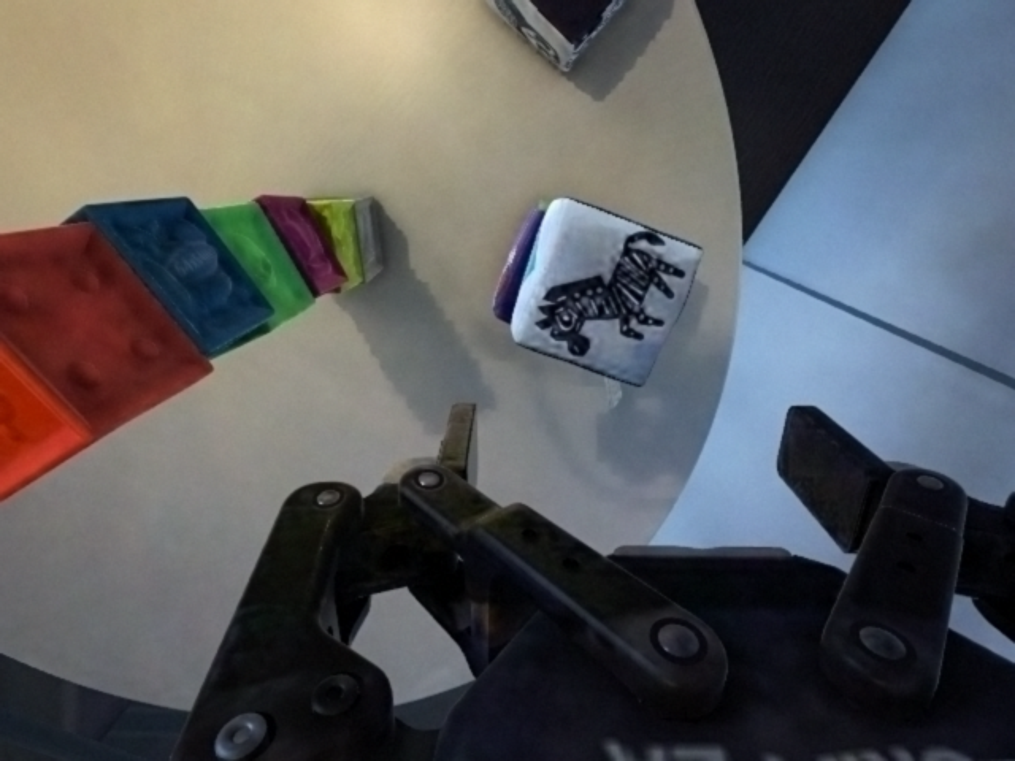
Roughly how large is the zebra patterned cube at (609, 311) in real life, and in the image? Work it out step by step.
Physical size ~ 8.2 cm
Opposite edges: (523, 278), (669, 334)
Size in pixels = sqrt((669 - 523)**2 + (334 - 278)**2) = 156 px
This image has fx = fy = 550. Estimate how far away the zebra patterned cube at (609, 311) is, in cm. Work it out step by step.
Depth = focal length * physical size / size in pixels = 550 * 8.2 / 156 = 28.9 cm
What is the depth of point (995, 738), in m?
0.065
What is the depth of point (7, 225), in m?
0.434
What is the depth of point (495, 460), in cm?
50.2
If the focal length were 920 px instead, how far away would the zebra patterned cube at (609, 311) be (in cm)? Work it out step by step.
Depth = focal length * physical size / size in pixels = 920 * 8.2 / 156 = 48.4 cm
